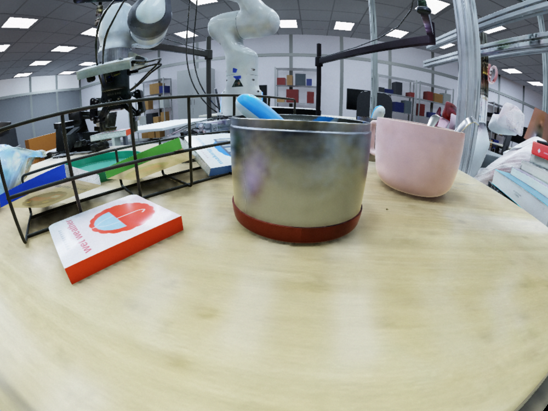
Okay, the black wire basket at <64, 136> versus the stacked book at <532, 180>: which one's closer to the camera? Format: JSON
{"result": "black wire basket"}
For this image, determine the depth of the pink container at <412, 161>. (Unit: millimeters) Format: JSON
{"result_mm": 247}
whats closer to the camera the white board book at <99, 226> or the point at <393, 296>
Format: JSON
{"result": "point at <393, 296>"}
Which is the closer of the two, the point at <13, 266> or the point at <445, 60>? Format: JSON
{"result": "point at <13, 266>"}
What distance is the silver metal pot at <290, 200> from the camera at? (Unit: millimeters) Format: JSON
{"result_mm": 160}
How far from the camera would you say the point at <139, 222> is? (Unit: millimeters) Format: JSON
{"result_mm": 169}
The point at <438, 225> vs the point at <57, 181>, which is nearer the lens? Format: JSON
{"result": "point at <57, 181>"}
